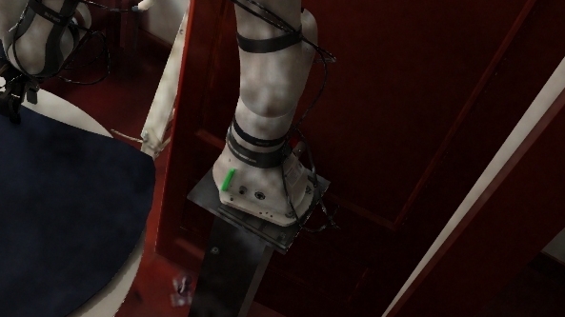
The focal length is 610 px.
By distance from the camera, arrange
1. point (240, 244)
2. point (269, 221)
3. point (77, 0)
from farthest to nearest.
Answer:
point (240, 244), point (269, 221), point (77, 0)

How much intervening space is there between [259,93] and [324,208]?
417 mm

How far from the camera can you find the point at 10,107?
1.25 metres

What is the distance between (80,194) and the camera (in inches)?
49.18

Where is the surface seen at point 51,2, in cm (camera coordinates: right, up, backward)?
(-36.3, 24.6, -98.6)

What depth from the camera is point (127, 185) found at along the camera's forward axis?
128.8 cm

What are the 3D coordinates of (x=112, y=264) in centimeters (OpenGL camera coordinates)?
(-31.7, -19.8, -116.3)

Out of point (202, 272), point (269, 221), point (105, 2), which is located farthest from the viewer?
point (105, 2)

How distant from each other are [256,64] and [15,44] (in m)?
0.41

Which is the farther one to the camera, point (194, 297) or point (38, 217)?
point (194, 297)

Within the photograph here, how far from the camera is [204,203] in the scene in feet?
4.23

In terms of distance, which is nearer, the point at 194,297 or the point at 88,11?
the point at 88,11

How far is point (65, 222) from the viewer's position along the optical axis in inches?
47.30

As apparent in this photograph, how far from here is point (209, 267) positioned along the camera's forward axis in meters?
1.53

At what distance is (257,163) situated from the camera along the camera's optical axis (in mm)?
1208

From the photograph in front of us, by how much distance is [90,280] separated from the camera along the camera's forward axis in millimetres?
1132

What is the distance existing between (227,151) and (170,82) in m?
0.77

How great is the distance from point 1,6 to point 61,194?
37.1 centimetres

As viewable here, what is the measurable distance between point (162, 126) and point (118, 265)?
97.0 cm

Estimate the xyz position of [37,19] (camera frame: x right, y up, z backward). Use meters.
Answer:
(-0.394, 0.224, -1.008)

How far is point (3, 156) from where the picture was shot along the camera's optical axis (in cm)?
126.6

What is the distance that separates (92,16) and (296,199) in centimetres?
136.1

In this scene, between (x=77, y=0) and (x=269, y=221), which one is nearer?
(x=77, y=0)
